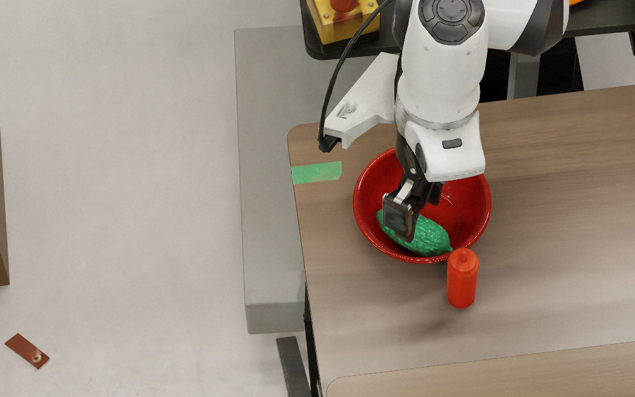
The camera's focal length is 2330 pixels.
From the red squeeze bottle at (459, 273), how far is the spot at pixel (328, 361), in feet? Reply in plain English.
The distance is about 0.6 ft.
what is distance between the spot at pixel (397, 383) and the spot at pixel (620, 139)
Measure in feet. Reply in plain English.
About 1.6 ft, straight-line.
Estimate the real-world distance between the spot at pixel (414, 87) and the spot at pixel (555, 282). Measure in feet. Reply in plain English.
roughly 1.2 ft
Depth estimate for the spot at pixel (423, 300), please. Measure in feet. Reply in plain English.
Somewhere near 8.8 ft.
depth from camera for the red squeeze bottle at (459, 273)
Measure in feet. Reply in plain English.
8.5 ft.
If I'm looking through this camera, how far away is the spot at pixel (397, 383), in feet? Reply in plain English.
Somewhere near 8.2 ft.
From the camera, how far is the spot at pixel (555, 282), in feet? Reply in plain English.
I'd estimate 8.8 ft.
